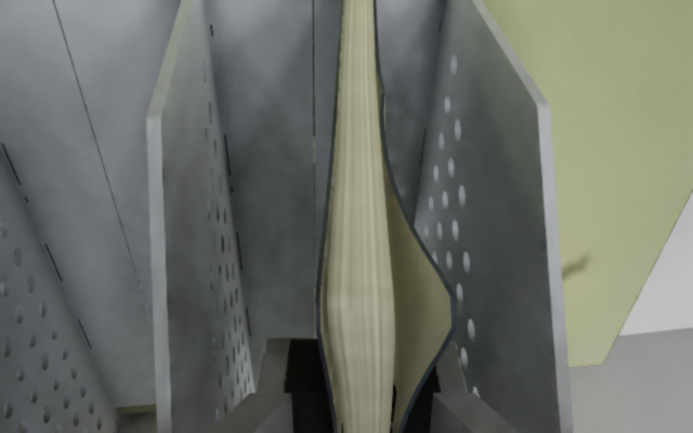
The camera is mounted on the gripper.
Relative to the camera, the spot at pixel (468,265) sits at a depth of 20.6 cm.
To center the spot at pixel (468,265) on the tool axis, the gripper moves 3.8 cm right and 2.3 cm down.
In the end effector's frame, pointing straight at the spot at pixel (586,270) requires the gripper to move down.
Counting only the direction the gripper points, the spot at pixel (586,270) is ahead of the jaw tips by 16.9 cm.
